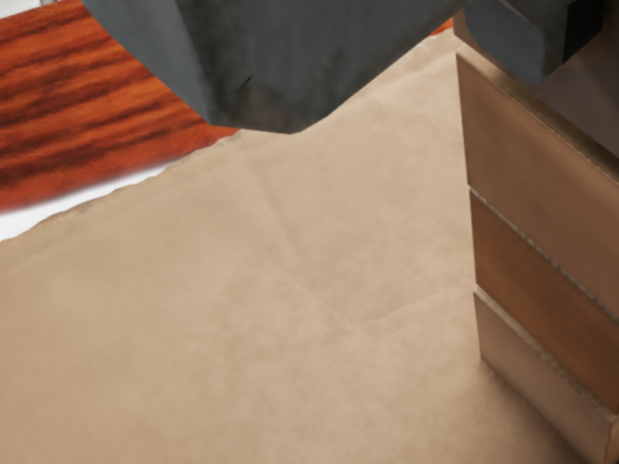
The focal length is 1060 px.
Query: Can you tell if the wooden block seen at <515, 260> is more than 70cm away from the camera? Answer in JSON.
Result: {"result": false}
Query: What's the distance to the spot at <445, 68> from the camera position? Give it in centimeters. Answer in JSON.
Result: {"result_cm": 44.5}
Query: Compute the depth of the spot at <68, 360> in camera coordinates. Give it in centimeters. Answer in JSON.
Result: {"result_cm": 40.7}
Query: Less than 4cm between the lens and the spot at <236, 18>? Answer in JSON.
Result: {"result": false}
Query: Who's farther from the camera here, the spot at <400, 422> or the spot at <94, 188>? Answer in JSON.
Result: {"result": "spot at <94, 188>"}
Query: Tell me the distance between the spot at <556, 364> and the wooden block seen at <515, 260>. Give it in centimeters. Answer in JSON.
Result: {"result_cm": 4.7}
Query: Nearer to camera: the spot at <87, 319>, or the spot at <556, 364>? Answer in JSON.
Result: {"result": "spot at <556, 364>"}
